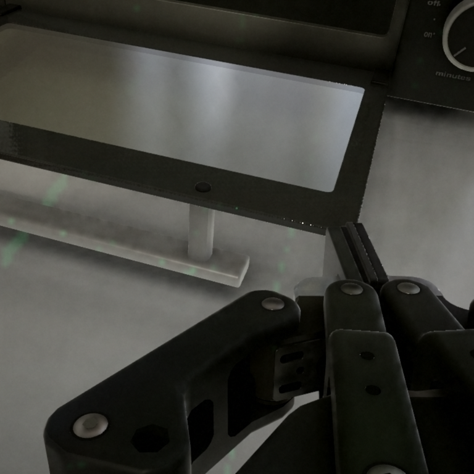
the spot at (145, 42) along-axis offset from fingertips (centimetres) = 23
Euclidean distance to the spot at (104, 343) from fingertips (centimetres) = 12
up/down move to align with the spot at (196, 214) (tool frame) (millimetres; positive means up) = -11
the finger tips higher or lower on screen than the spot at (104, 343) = higher
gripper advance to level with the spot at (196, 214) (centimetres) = 6
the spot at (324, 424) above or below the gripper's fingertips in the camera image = below
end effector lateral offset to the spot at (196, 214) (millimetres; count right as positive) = -49
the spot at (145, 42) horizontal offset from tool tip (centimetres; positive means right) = -9
